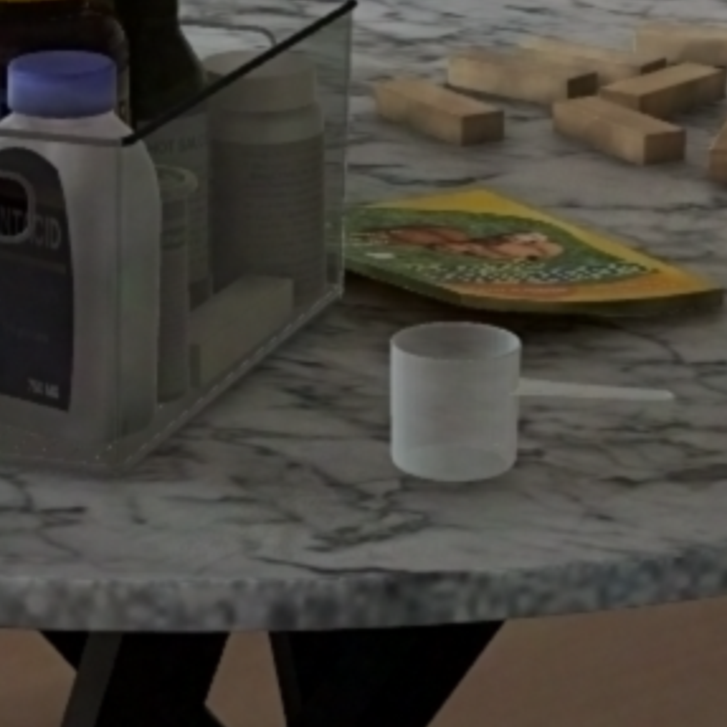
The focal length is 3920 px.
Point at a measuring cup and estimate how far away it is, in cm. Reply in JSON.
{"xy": [442, 386], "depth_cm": 140.0}
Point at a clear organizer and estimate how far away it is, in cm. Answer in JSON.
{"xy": [196, 203], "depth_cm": 144.4}
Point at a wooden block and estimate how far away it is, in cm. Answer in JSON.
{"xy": [588, 117], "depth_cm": 187.9}
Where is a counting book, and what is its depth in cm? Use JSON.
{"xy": [505, 241], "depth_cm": 169.0}
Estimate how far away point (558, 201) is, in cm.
178.6
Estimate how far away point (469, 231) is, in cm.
170.5
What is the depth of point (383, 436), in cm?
146.0
